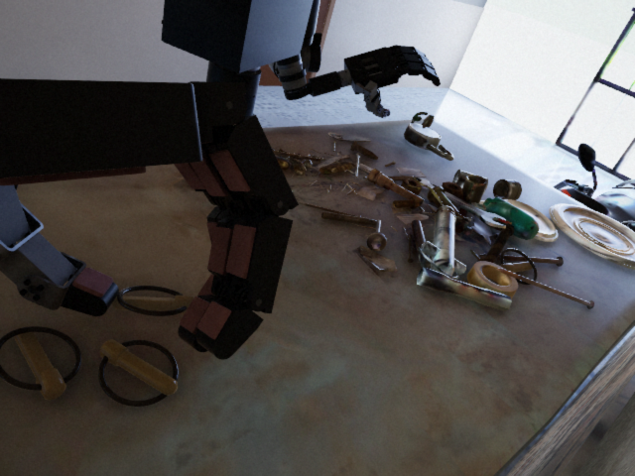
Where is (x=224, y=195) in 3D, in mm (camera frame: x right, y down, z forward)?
(-57, -26, 285)

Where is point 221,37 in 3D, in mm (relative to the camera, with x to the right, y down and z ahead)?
(-174, -366, 846)

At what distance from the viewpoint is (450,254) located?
0.492 metres

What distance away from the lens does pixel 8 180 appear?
0.674ft

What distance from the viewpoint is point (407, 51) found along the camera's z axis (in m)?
1.342

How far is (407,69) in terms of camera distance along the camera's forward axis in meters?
1.302

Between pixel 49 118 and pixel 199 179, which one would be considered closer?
pixel 49 118

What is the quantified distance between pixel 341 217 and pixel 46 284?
31.0cm

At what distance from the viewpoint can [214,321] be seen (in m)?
0.260

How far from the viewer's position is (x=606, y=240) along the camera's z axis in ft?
2.251

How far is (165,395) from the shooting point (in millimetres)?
294

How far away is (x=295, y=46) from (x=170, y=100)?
0.920 m

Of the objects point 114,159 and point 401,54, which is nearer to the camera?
point 114,159

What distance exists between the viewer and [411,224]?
561 mm

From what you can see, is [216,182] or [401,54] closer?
[216,182]

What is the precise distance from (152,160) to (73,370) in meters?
0.157

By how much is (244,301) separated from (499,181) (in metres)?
0.552
